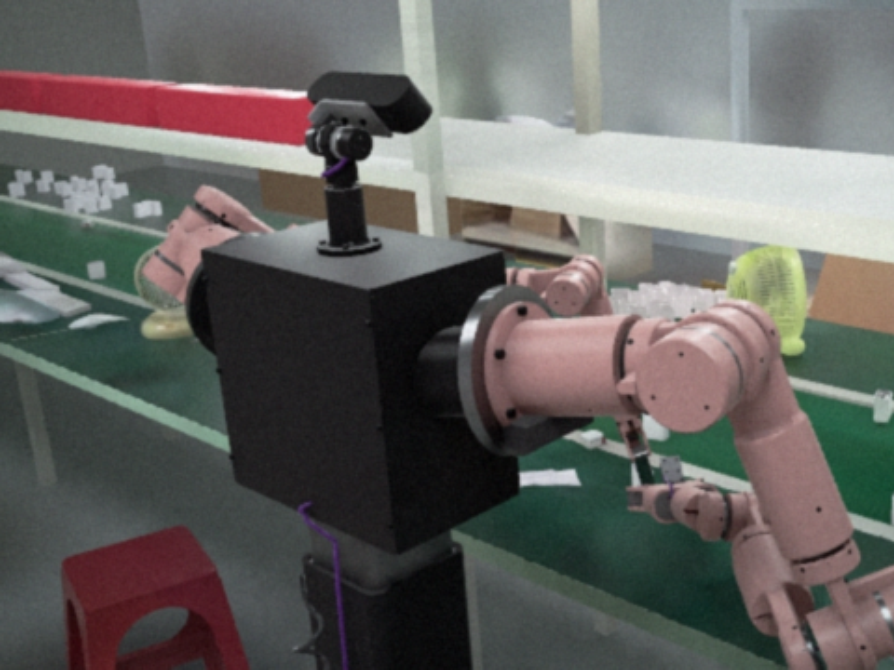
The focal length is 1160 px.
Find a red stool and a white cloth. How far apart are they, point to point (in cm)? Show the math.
Red stool: at (110, 572), depth ≈ 227.8 cm
White cloth: at (541, 477), depth ≈ 187.8 cm
Gap in the image plane ≈ 89.7 cm
Depth gap = 227.8 - 187.8 = 40.0 cm
Straight-line distance = sqrt(gap in the image plane^2 + depth gap^2) = sqrt(89.7^2 + 40.0^2) = 98.2 cm
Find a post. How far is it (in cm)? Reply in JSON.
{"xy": [587, 60], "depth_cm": 236.2}
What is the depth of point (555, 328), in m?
1.073
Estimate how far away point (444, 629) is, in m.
1.339
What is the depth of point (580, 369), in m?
1.040
